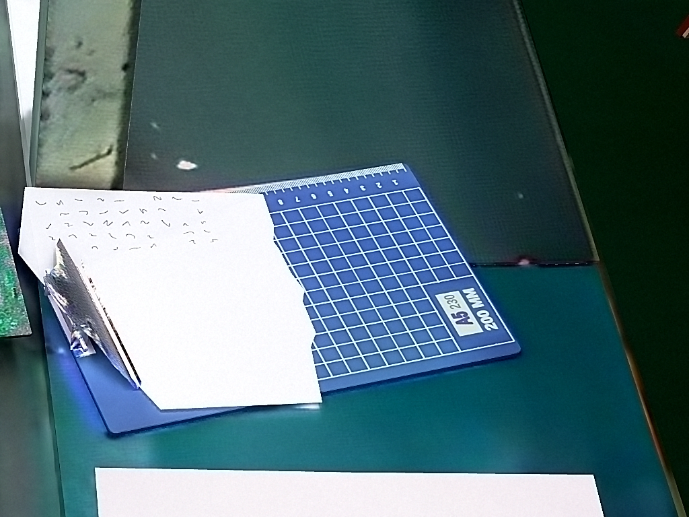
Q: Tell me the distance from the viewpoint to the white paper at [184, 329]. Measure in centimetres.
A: 143
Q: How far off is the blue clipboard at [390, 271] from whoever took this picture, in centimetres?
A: 149
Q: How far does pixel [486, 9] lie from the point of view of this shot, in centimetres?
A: 168
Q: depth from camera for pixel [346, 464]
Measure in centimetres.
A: 138
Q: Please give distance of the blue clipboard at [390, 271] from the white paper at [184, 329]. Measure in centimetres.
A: 13
